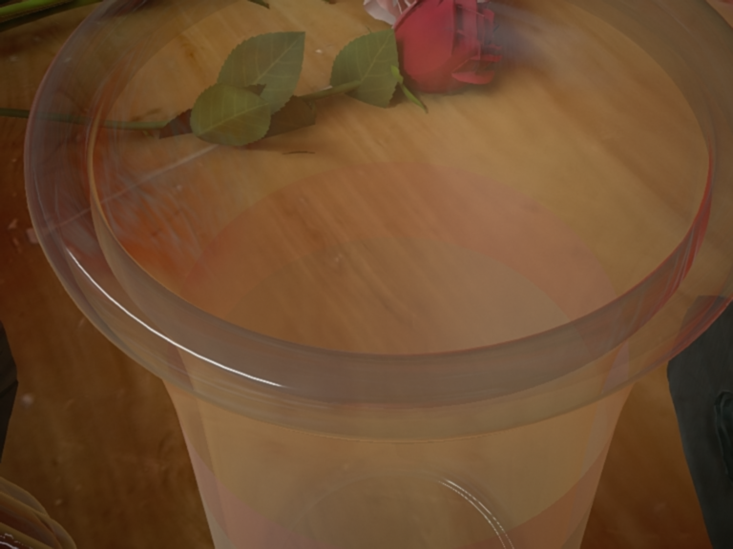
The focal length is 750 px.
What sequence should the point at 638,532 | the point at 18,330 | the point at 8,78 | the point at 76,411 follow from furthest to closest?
the point at 8,78 > the point at 18,330 > the point at 76,411 > the point at 638,532

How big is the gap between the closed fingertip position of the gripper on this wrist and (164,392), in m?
0.183

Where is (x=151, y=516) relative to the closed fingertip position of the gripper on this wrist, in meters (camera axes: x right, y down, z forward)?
(-0.067, 0.069, 0.139)

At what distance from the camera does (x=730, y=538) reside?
0.304 ft

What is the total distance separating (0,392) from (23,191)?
0.258 meters

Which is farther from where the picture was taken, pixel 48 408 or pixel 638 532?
pixel 48 408

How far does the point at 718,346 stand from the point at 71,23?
406 millimetres

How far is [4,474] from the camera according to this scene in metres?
0.256

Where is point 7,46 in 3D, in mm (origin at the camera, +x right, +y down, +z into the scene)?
(-192, -122, 402)

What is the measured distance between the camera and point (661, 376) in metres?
0.271

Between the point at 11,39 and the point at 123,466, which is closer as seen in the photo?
the point at 123,466

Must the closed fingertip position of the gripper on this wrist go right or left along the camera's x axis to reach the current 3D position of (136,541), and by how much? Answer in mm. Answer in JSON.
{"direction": "left", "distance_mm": 71}

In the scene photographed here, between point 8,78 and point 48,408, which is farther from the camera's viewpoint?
point 8,78

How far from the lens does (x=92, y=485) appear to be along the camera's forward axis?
25.3cm

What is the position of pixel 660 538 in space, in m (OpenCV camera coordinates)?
(0.093, 0.083, 0.237)

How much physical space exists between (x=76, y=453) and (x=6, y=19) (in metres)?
0.250

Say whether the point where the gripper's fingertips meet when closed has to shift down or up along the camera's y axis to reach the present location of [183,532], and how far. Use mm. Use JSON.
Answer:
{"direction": "down", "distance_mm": 74}

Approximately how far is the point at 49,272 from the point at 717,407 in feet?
0.904

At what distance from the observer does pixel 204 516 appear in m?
0.245

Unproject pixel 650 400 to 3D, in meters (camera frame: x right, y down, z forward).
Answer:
(0.100, 0.045, 0.266)

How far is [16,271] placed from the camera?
30.9cm

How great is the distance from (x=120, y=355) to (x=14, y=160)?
0.127 metres

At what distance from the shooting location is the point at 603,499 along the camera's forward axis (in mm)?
245

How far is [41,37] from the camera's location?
0.406 meters

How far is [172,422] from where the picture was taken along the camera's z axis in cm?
26.6

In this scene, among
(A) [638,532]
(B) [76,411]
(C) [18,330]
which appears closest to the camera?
(A) [638,532]
